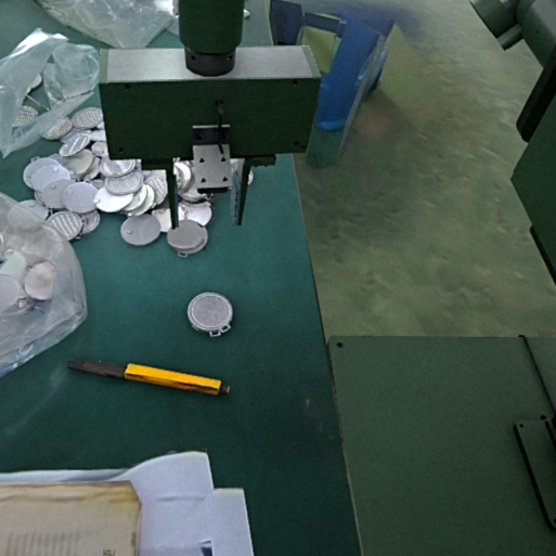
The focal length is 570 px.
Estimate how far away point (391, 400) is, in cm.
101.9
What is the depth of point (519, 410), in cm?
101.8
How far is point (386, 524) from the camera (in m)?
0.882
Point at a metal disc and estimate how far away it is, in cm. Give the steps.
Position in the image: (203, 309)
Opposite edges: (187, 310), (232, 313)
Size in the image = √((232 - 187)² + (313 - 310)²) = 45 px
True size ≈ 4.2 cm
Distance from the camera = focal length · true size / size in the image = 570 · 4.2 / 45 = 53.2 cm
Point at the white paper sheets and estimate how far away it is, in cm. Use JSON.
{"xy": [214, 518], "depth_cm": 33.1}
